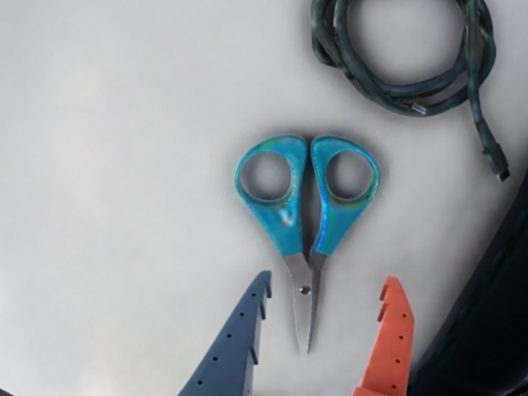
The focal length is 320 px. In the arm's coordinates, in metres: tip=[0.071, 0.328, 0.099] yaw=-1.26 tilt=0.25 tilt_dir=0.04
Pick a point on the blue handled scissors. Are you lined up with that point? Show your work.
Blue handled scissors: pixel (293, 149)
Where the gripper would land: (303, 257)
Error right in the image ≈ -0.003 m
Error up in the image ≈ 0.052 m
Image right, in the arm's axes = (cos(yaw), sin(yaw)) = (cos(-1.26), sin(-1.26)) = (0.306, -0.952)
Image up, in the arm's axes = (-sin(yaw), cos(yaw)) = (0.952, 0.306)
Move = error right × image right + error up × image up = -0.003 × (0.306, -0.952) + 0.052 × (0.952, 0.306) = (0.049, 0.019) m
Goal = tip + move = (0.071, 0.328) + (0.049, 0.019) = (0.120, 0.347) m
Length of the move = √(0.049² + 0.019²) = 0.053 m
Lined up (within 0.02 m)? 0.053 ≥ 0.02, so no
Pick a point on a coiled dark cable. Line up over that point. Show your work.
Coiled dark cable: pixel (468, 45)
Where the gripper would land: (303, 257)
Error right in the image ≈ 0.063 m
Error up in the image ≈ 0.096 m
Image right, in the arm's axes = (cos(yaw), sin(yaw)) = (cos(-1.26), sin(-1.26)) = (0.306, -0.952)
Image up, in the arm's axes = (-sin(yaw), cos(yaw)) = (0.952, 0.306)
Move = error right × image right + error up × image up = 0.063 × (0.306, -0.952) + 0.096 × (0.952, 0.306) = (0.111, -0.031) m
Goal = tip + move = (0.071, 0.328) + (0.111, -0.031) = (0.182, 0.297) m
Length of the move = √(0.111² + (-0.031)²) = 0.115 m
Already lined up (within 0.02 m)? 0.115 ≥ 0.02, so no
